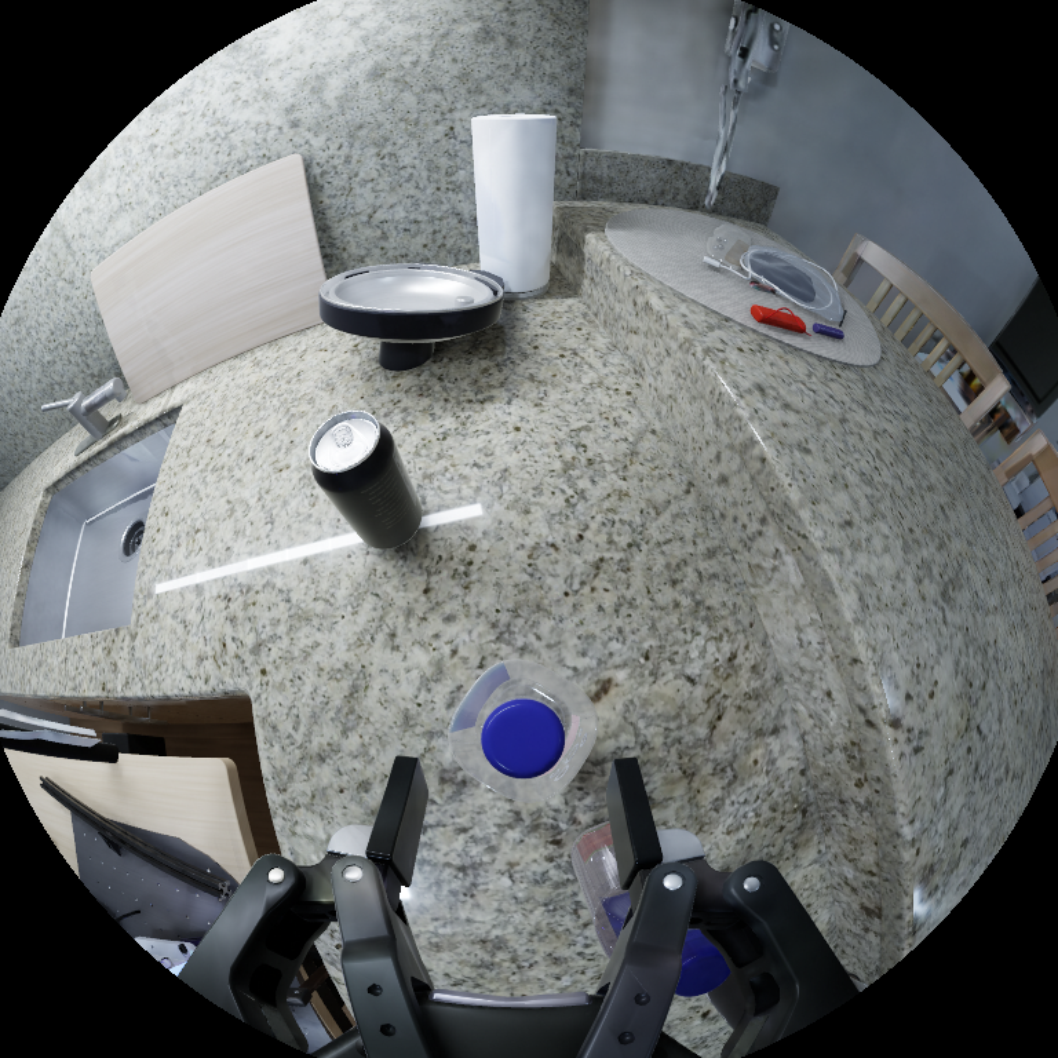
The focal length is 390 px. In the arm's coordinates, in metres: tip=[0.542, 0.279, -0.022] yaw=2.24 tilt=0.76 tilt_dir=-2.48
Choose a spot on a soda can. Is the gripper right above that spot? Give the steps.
Soda can: at (376, 515)
Where the gripper would land: (518, 767)
Error right in the image ≈ -0.111 m
Error up in the image ≈ 0.155 m
Image right, in the arm's axes = (cos(yaw), sin(yaw)) = (cos(2.24), sin(2.24)) = (-0.620, 0.784)
Image up, in the arm's axes = (-sin(yaw), cos(yaw)) = (-0.784, -0.620)
Move = error right × image right + error up × image up = -0.111 × (-0.620, 0.784) + 0.155 × (-0.784, -0.620) = (-0.053, -0.183) m
Target = tip + move = (0.542, 0.279) + (-0.053, -0.183) = (0.489, 0.096) m
Distance to move = √((-0.053)² + (-0.183)²) = 0.191 m
Lined up (within 0.02 m)? 0.191 ≥ 0.02, so no
